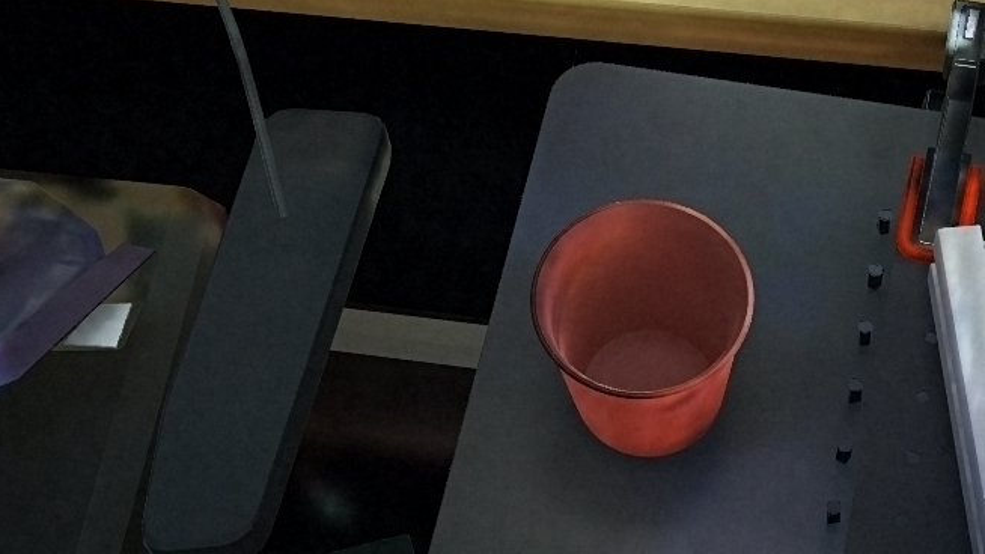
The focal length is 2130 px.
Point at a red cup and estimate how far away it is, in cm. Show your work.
Position in the image: (619, 354)
Endpoints: (593, 210), (710, 424)
Size in pixels = sqrt((710 - 593)^2 + (424 - 210)^2) = 244 px
Physical size ≈ 9.5 cm
Distance from the camera = focal length * physical size / size in pixels = 2130 * 9.5 / 244 = 82.9 cm
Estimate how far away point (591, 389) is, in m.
0.77
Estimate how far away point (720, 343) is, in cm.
81.9
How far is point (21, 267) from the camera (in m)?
1.13
